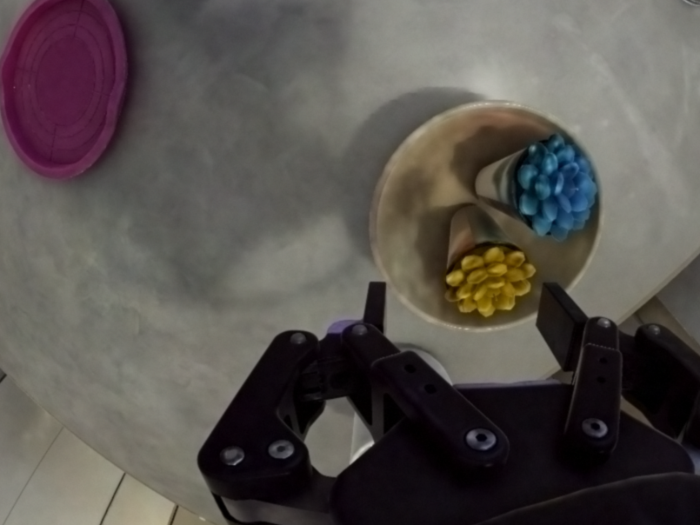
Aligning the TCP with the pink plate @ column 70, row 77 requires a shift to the left.
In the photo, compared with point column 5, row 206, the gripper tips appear lower.
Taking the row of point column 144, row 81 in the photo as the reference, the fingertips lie below it.
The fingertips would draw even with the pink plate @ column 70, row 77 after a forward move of 10.9 centimeters.
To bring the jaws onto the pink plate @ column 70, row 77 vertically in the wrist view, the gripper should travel 14.3 centimeters up.
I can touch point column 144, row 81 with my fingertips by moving 23.2 centimeters left, 12.3 centimeters up and 11.7 centimeters forward.
